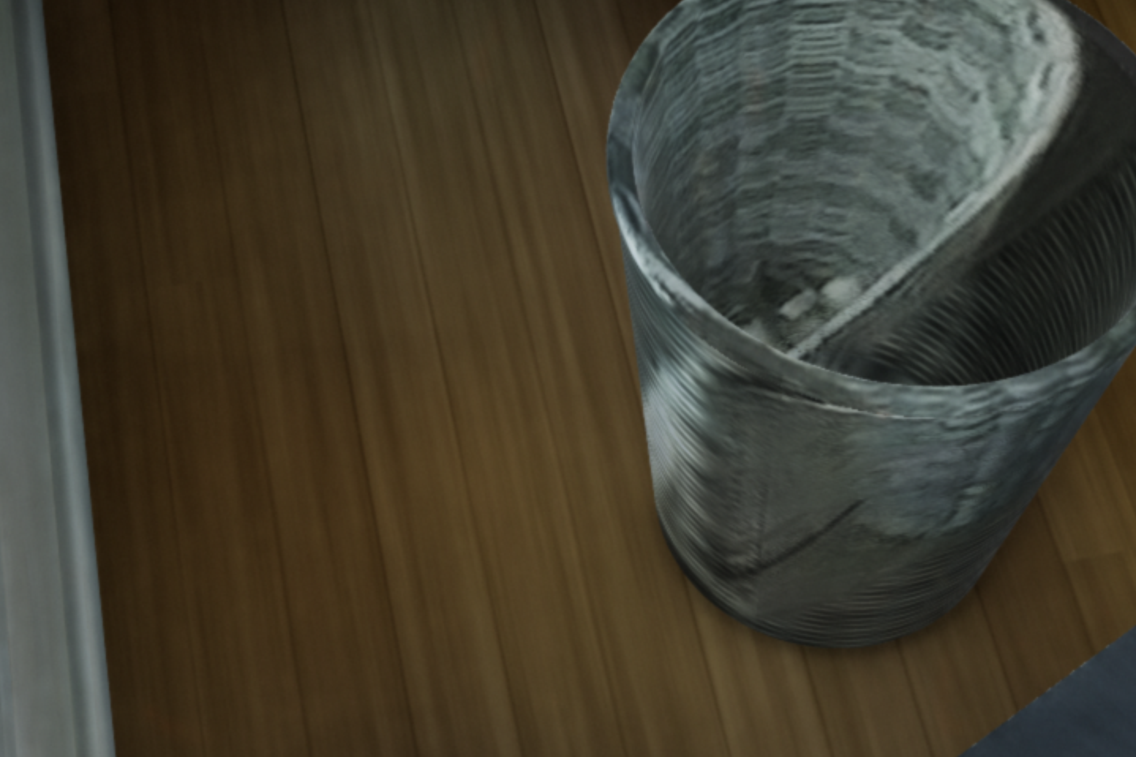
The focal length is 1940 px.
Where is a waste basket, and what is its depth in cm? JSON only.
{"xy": [855, 267], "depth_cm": 116.4}
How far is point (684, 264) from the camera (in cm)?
107.7
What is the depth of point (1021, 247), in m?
1.083
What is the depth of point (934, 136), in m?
1.064
